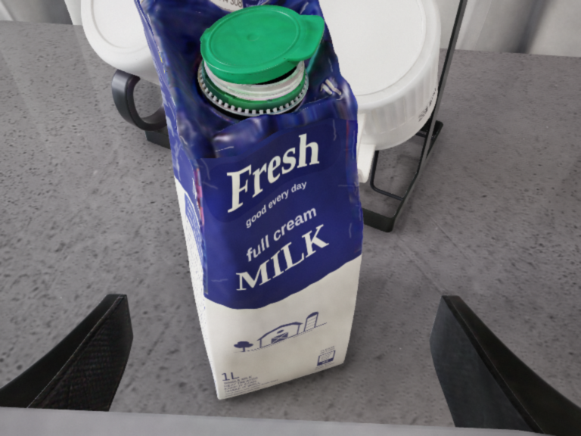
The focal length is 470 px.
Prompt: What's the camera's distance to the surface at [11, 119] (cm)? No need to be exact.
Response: approximately 43 centimetres

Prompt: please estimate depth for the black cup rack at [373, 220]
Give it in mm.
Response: approximately 337 millimetres

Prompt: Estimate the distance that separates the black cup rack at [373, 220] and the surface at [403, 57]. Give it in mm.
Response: approximately 139 millimetres

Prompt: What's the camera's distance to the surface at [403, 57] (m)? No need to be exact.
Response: approximately 0.22 metres

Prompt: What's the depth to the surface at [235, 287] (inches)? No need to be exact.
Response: approximately 6 inches

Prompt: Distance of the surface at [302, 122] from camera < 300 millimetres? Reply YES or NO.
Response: YES

